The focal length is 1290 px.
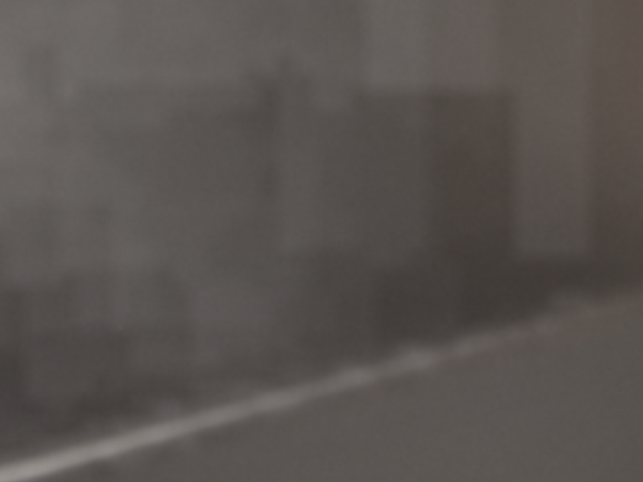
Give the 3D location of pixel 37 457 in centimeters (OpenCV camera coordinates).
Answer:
(-4.6, 3.5, 21.1)

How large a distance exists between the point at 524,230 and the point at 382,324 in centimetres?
3.9

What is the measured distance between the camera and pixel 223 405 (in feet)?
0.762

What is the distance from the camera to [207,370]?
0.229 m

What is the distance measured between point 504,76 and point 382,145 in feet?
0.106

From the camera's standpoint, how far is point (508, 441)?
0.762 ft

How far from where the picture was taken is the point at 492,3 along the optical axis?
9.84 inches

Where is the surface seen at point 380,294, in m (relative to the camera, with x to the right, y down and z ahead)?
(0.011, 0.010, 0.249)

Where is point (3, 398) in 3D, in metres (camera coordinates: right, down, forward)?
(-0.051, 0.025, 0.205)

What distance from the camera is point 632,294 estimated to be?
0.295 m

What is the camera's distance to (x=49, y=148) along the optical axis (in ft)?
0.654

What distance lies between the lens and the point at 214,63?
21.4cm

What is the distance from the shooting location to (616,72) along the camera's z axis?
0.276 metres

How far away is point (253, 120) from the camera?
22.2 cm
